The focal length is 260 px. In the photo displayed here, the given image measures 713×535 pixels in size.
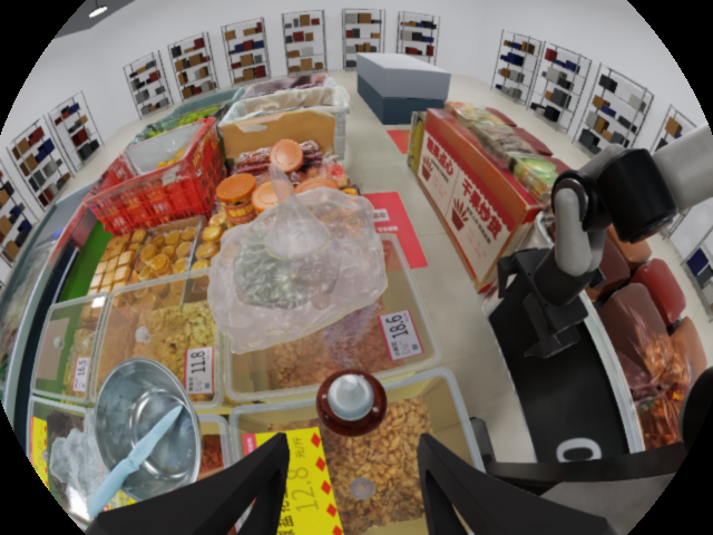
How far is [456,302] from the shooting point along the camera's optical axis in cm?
147.5

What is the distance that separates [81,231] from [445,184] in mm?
2418

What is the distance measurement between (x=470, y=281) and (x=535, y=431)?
3.272ft

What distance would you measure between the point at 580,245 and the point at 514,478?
665mm

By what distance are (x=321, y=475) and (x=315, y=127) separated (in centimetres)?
92.5

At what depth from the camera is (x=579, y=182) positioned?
0.518 feet

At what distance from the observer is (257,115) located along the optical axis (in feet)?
2.46

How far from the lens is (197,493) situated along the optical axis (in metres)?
0.04

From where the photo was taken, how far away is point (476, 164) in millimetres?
1278

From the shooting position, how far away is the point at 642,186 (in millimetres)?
96

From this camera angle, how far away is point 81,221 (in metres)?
0.94

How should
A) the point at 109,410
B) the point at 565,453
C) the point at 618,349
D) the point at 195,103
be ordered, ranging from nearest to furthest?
the point at 109,410 < the point at 618,349 < the point at 565,453 < the point at 195,103

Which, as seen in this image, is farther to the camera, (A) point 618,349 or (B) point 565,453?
(B) point 565,453

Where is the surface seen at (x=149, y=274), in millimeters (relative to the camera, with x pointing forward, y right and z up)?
(555, -559, -20)

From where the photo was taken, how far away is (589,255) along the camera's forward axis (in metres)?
0.17

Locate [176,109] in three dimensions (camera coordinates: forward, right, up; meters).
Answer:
(1.088, -1.059, 0.928)

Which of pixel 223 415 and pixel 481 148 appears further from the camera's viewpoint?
pixel 481 148
